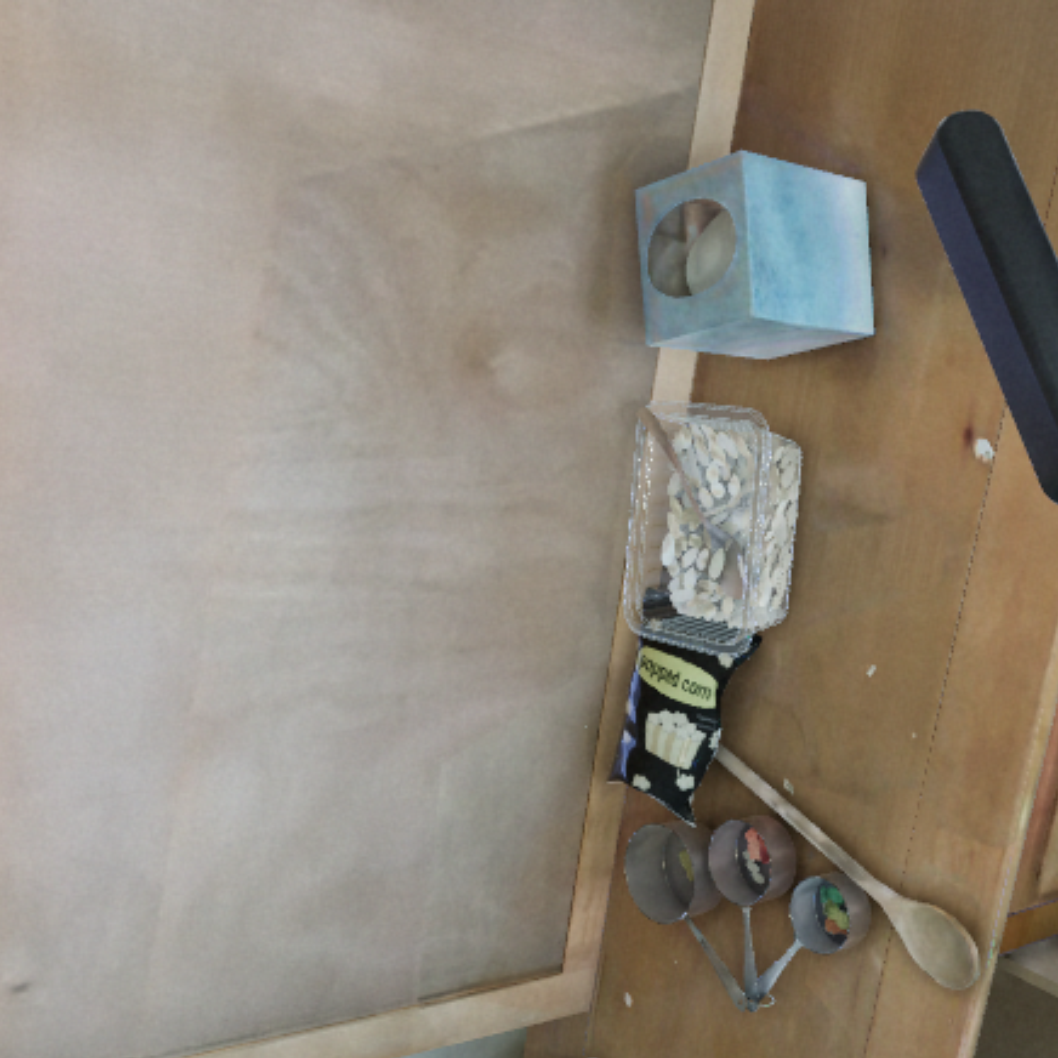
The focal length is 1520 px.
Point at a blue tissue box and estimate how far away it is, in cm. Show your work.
Position in the image: (736, 219)
Endpoints: (640, 261), (868, 248)
Size in the image = √((868 - 640)² + (261 - 248)²) = 228 px
True size ≈ 16.7 cm
Distance = focal length × true size / size in the image = 1520 × 16.7 / 228 = 111.3 cm
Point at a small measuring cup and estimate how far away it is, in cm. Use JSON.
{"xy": [852, 894], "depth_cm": 115.9}
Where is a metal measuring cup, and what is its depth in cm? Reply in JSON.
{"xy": [658, 843], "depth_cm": 131.5}
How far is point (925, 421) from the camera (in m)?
1.100
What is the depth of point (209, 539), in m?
1.027
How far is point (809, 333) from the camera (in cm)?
110.4
